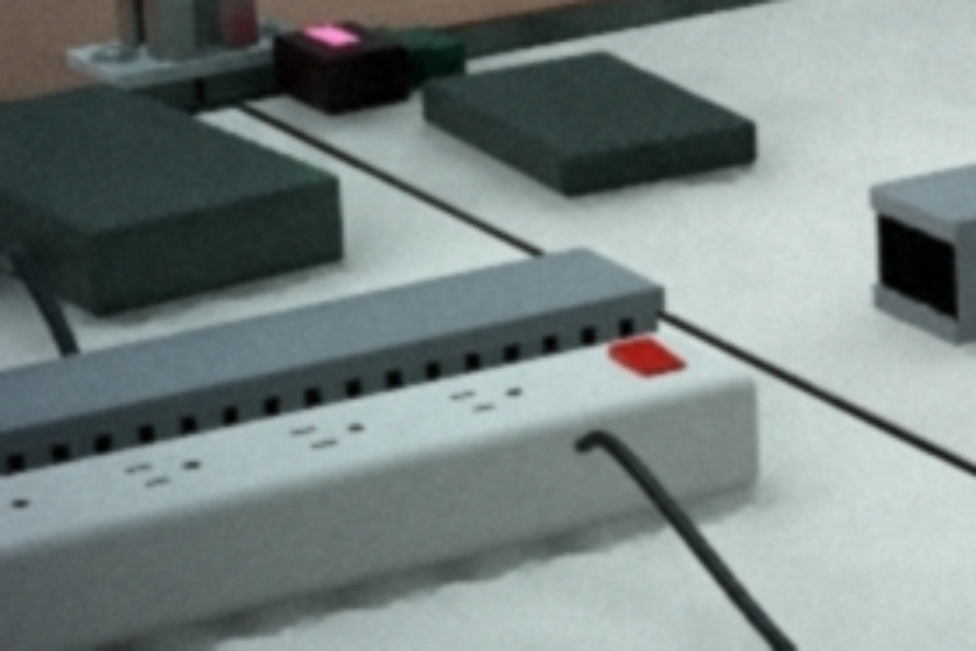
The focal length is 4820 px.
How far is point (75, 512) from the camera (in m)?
1.25
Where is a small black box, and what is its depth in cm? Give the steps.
Location: (320, 68)
Opposite edges: (277, 79), (465, 48)
Apparent size = sqrt((465 - 277)^2 + (79 - 48)^2) = 191 px
Actual size ≈ 7.0 cm
Distance from the camera = focal length * actual size / apparent size = 4820 * 7.0 / 191 = 176.6 cm
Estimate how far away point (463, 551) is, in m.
1.30
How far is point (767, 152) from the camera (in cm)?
168.4
